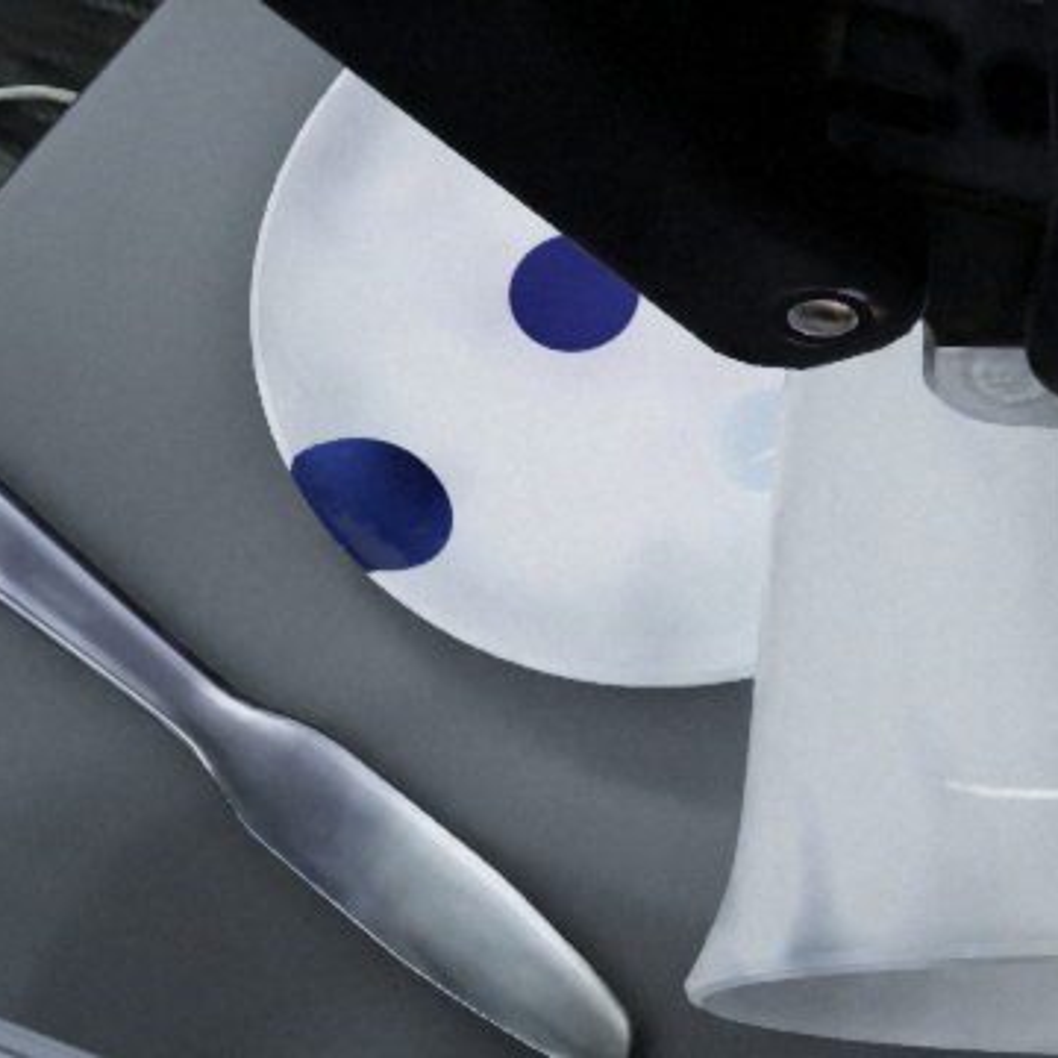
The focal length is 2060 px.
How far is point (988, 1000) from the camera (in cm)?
24.0
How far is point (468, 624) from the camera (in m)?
0.325
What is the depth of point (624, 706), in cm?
34.2
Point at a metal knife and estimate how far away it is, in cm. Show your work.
Position in the image: (83, 612)
Edges: (232, 809), (304, 723)
Size in the image = sqrt((304 - 232)**2 + (809 - 723)**2) = 112 px
True size ~ 1.8 cm
Depth = focal length * true size / size in the image = 2060 * 1.8 / 112 = 33.1 cm
